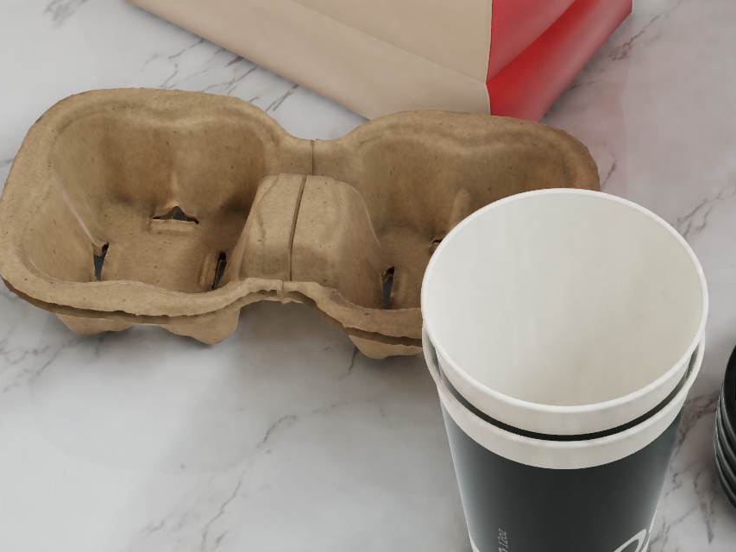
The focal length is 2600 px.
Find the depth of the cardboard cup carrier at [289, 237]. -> roughly 923 mm
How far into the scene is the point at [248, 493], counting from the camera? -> roughly 912 mm
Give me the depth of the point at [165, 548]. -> roughly 899 mm
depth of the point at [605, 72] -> roughly 1034 mm
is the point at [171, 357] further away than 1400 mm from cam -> no
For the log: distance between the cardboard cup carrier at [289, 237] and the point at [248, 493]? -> roughly 92 mm
